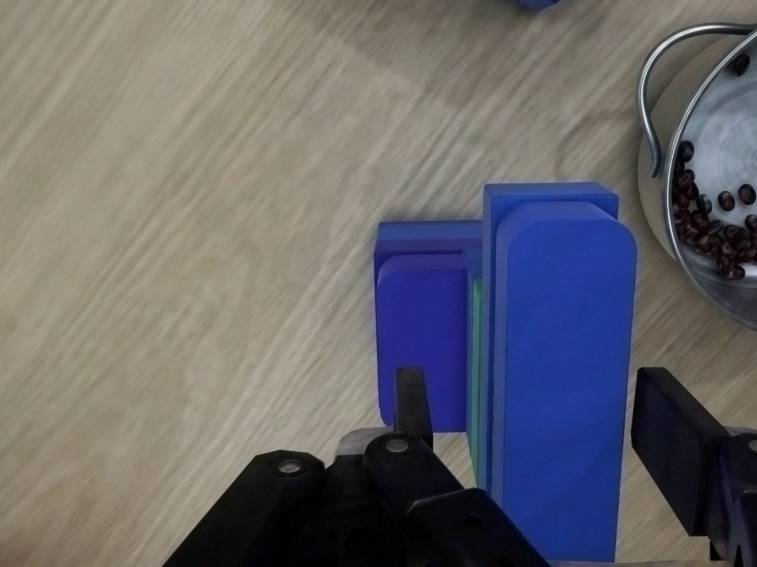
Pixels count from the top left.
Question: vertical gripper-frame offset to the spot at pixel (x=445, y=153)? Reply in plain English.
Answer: Just 46 mm up.

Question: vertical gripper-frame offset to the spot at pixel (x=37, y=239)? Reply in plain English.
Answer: Just 8 mm up.

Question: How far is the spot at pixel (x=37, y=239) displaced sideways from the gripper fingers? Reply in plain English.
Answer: My estimate is 189 mm to the left.

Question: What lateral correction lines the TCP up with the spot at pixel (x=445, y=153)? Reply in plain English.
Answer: That's 11 mm to the left.

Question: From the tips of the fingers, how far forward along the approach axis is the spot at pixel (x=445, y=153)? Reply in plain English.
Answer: About 140 mm.

